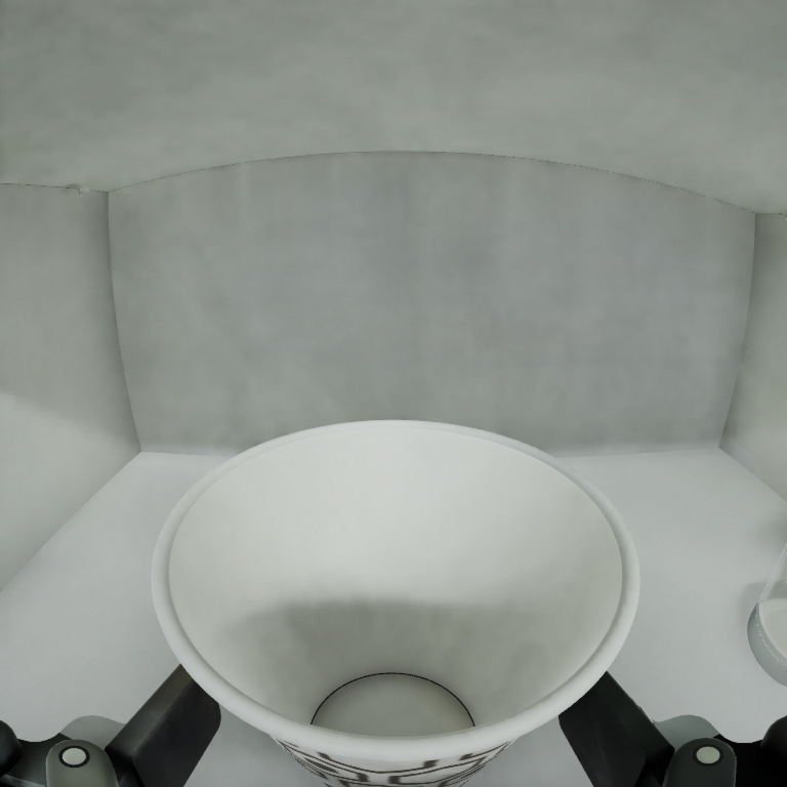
What about the patterned paper cup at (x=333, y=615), within 74 millimeters of the jaw tips?
yes

Move the jaws to point at the spot at (x=8, y=415): how far each way?
236 millimeters to the left, 64 millimeters up

what move, relative to the hand itself, reaches the spot at (x=296, y=273)
68 millimeters to the left, 168 millimeters up, 177 millimeters forward

